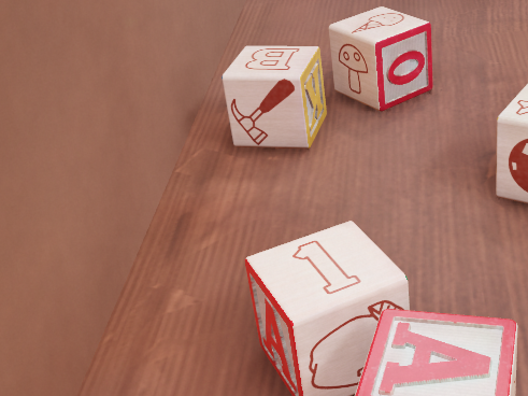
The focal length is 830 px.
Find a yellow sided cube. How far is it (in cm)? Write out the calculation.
Position in the image: (290, 80)
Endpoints: (274, 46), (274, 147)
Size in the image = 147 − 46 = 101 px
Real size ≈ 3.9 cm
Depth = focal length × real size ÷ size in the image = 830 × 3.9 ÷ 101 = 32.0 cm
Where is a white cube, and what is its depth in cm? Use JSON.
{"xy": [331, 281], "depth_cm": 19.3}
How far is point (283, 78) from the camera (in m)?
0.296
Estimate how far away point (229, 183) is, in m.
0.295
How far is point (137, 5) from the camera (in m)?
0.273
